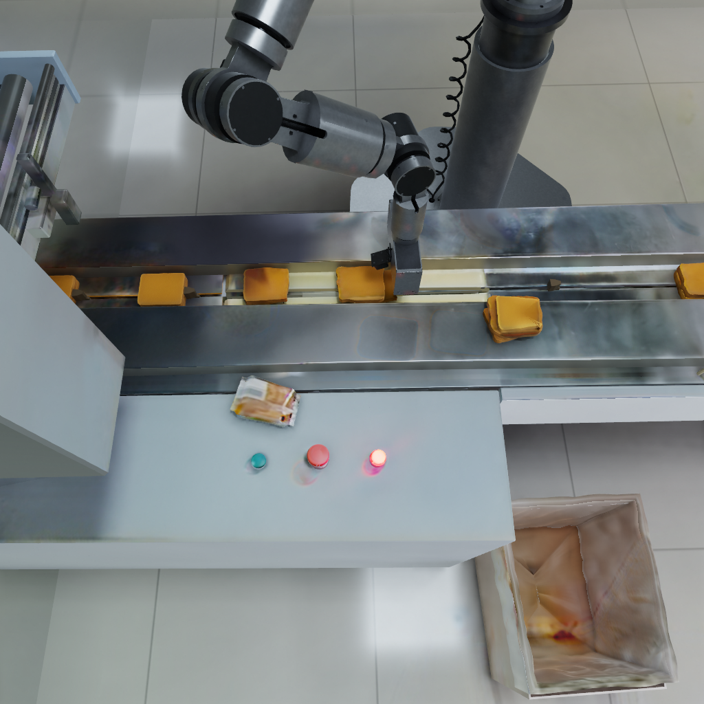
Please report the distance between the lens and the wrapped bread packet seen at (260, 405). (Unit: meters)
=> 0.99 m
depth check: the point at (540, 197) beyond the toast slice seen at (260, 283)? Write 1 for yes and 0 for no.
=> 1
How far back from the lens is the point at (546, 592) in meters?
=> 1.57 m
